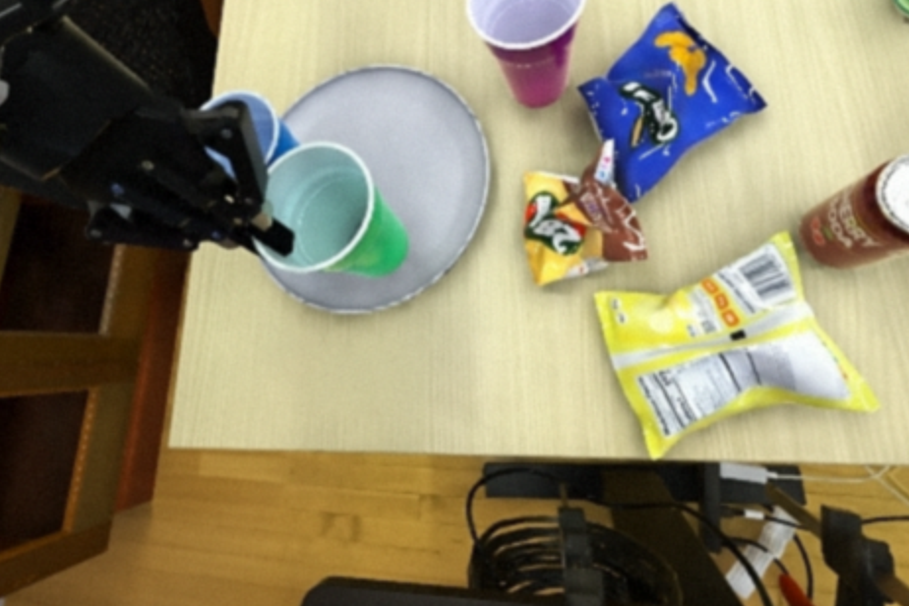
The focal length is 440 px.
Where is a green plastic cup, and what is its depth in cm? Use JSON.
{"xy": [335, 180], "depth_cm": 35.1}
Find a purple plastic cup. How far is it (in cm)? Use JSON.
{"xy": [534, 60], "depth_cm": 34.9}
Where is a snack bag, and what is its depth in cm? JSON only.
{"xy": [597, 231], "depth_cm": 35.1}
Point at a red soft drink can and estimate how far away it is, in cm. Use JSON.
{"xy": [886, 195], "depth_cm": 26.7}
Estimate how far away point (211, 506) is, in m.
1.164
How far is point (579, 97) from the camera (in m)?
0.436
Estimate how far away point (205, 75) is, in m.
0.854
